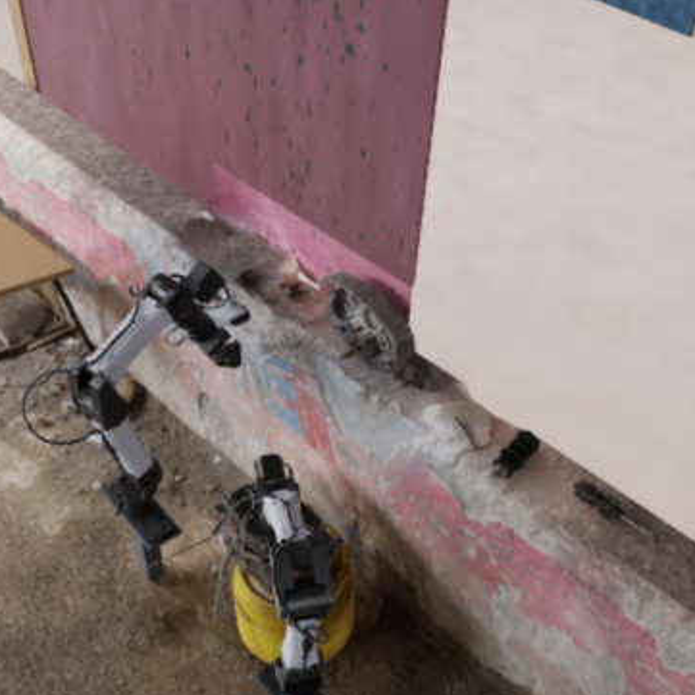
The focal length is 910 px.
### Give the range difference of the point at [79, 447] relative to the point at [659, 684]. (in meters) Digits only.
0.9

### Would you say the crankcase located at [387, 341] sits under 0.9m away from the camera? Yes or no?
No.

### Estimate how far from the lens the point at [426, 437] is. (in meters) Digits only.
1.8

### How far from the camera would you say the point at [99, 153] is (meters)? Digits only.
2.5

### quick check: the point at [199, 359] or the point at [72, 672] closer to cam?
point at [72, 672]

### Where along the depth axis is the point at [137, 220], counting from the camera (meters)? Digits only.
2.3

